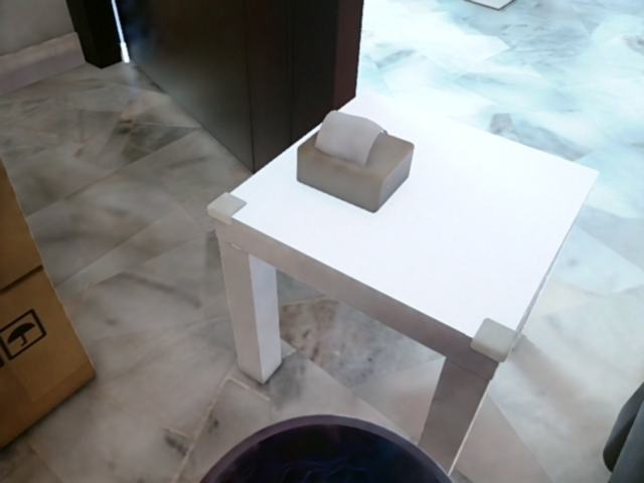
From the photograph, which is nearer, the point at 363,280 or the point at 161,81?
the point at 363,280

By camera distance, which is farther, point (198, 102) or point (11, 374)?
point (198, 102)

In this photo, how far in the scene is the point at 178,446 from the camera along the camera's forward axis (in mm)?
767

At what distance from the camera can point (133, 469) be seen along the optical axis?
0.742 m

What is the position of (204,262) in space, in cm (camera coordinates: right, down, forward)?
(-22.0, 3.9, 102.1)

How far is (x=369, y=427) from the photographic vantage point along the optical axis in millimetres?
524

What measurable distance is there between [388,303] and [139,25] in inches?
46.56

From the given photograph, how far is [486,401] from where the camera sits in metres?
0.834

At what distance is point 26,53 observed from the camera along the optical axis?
4.656 ft

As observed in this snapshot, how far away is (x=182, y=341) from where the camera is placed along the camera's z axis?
0.893 m

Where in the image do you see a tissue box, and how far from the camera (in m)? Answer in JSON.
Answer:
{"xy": [363, 154], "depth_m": 0.591}

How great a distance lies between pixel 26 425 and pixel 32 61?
41.57 inches

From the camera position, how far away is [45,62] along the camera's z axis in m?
1.469

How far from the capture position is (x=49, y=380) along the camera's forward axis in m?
0.764

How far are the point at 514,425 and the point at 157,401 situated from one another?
53.4 cm

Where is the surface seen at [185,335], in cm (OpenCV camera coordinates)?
(-22.6, 15.6, 90.1)

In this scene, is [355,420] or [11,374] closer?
[355,420]

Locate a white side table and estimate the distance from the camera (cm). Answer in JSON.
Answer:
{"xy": [504, 214], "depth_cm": 62.5}

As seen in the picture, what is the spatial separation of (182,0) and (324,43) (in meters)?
0.486
